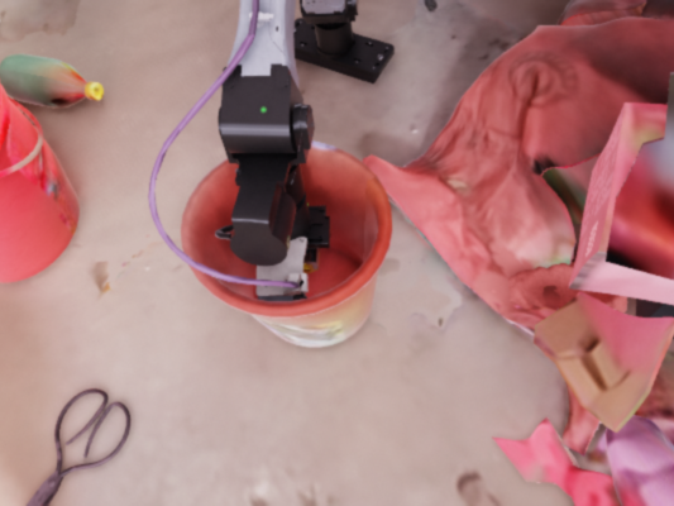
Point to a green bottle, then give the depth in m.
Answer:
(36, 89), 0.965 m

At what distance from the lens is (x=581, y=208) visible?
784 millimetres

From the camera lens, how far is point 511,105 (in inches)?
30.34

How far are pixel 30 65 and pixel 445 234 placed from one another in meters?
0.773

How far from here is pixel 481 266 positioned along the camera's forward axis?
0.765 m

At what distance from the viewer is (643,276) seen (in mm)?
553

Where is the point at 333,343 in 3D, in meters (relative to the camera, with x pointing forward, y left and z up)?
(0.758, 0.005, -0.122)

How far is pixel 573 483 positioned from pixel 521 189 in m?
0.367

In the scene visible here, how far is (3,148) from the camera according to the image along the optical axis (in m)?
0.682

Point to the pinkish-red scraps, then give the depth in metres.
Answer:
[558, 464], 0.664 metres

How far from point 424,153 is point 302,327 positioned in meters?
0.375

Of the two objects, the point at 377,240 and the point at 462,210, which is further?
the point at 462,210

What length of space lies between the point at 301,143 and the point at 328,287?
305mm

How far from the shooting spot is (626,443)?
62.7 centimetres

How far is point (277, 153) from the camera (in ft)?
1.833

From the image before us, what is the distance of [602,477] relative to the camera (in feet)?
2.120

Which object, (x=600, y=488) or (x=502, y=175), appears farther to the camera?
(x=502, y=175)

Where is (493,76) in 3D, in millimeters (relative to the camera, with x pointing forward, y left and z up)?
(799, -220, 248)

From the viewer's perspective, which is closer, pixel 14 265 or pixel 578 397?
pixel 578 397

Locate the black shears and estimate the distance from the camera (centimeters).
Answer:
(51, 491), 70.6 centimeters
